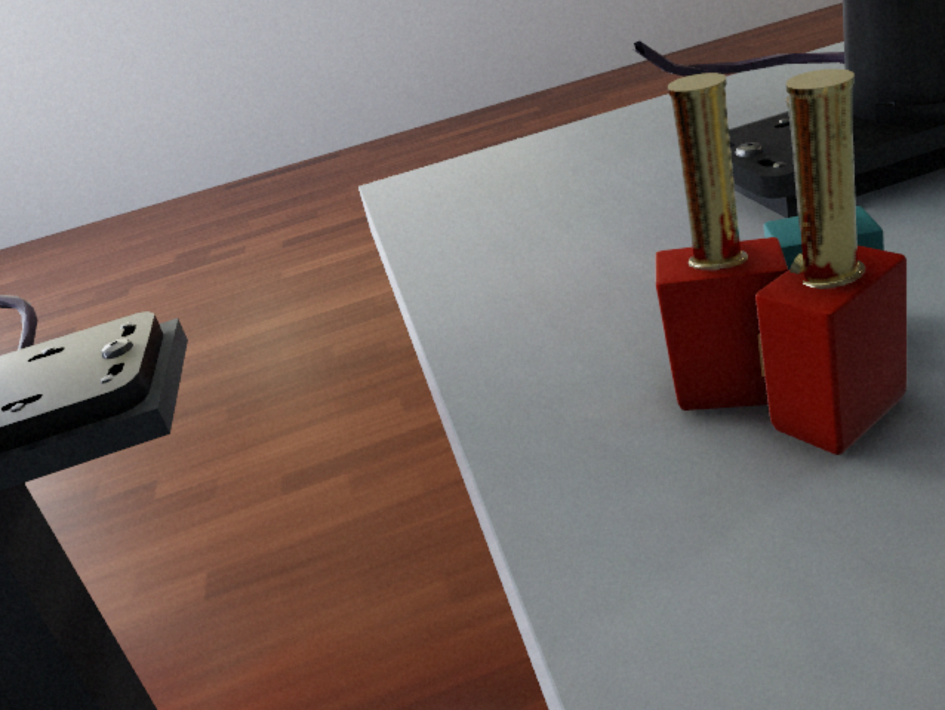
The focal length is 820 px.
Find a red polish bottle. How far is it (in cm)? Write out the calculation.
Position in the image: (809, 380)
Edges: (760, 350), (906, 350)
Size in pixels = 906 - 760 = 146 px
Actual size ≈ 4.1 cm
Distance = focal length · actual size / size in pixels = 820 · 4.1 / 146 = 23.0 cm
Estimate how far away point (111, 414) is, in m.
0.304
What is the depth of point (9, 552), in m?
0.334
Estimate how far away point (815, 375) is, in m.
0.212
